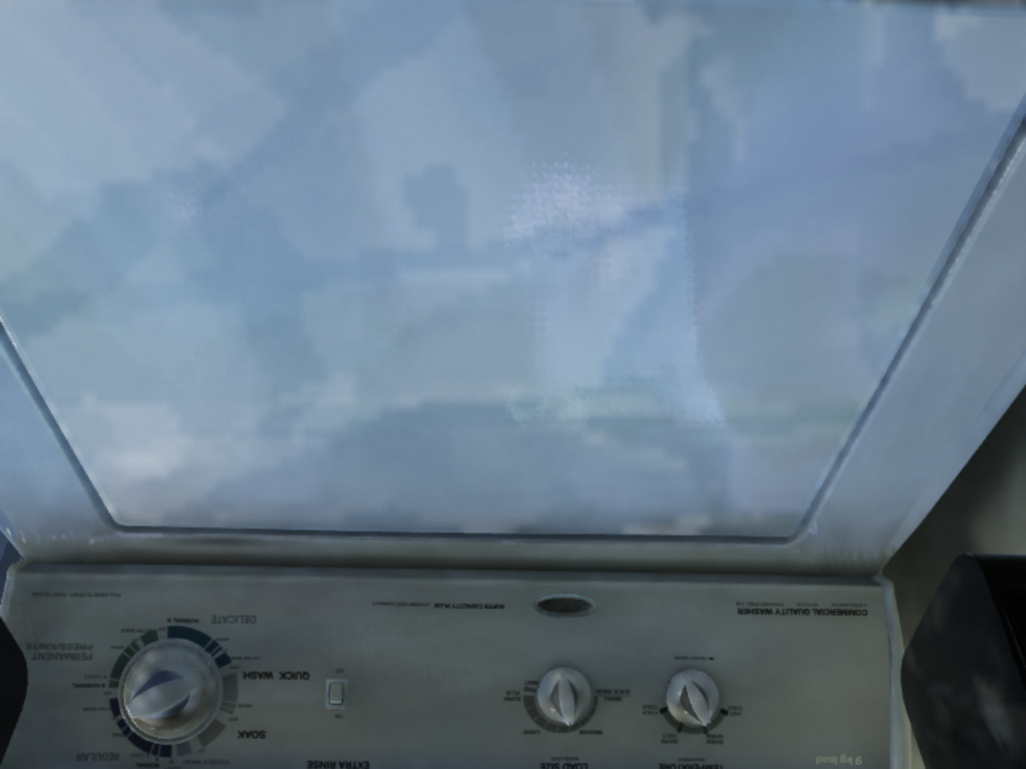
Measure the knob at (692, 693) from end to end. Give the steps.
Real size ≈ 3.9 cm
Endpoints: (690, 724), (694, 670)
Size in pixels = √((694 − 690)² + (724 − 670)²) = 54 px
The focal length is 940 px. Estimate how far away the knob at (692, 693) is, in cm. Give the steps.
Depth = focal length × real size / size in pixels = 940 × 3.9 / 54 = 67.9 cm
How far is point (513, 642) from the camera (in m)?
0.702
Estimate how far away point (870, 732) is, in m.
0.702
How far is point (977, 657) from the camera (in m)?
0.077
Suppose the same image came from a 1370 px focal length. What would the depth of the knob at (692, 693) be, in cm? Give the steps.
Depth = focal length × real size / size in pixels = 1370 × 3.9 / 54 = 98.9 cm
